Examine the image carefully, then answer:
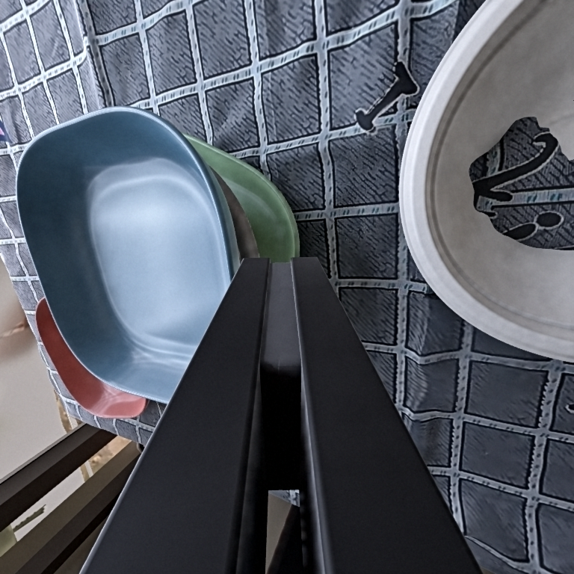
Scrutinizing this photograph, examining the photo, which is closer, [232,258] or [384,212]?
[232,258]

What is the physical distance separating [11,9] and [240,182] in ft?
0.829

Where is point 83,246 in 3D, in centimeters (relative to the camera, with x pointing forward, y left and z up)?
(17.1, 13.4, 2.7)

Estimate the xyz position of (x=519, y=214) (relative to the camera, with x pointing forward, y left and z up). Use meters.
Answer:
(0.121, -0.109, 0.034)

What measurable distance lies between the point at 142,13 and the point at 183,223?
0.506 ft

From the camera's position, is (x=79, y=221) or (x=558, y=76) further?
(x=79, y=221)

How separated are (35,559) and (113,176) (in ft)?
3.944

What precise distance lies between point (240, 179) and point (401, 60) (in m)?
0.102

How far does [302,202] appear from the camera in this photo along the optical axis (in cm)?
16.3

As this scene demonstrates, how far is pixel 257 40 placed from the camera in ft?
0.484

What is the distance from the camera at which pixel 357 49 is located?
13.0 cm

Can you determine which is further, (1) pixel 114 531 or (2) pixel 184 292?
(2) pixel 184 292

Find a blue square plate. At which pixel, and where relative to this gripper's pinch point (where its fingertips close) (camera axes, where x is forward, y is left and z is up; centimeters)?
(112,210), offset (8.6, 10.3, 5.2)

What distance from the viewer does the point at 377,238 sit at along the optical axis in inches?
6.01

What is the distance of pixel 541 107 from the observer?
4.35 inches

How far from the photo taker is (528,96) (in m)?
0.108

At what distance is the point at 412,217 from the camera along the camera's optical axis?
10.1 cm

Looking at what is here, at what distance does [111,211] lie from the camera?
0.155m
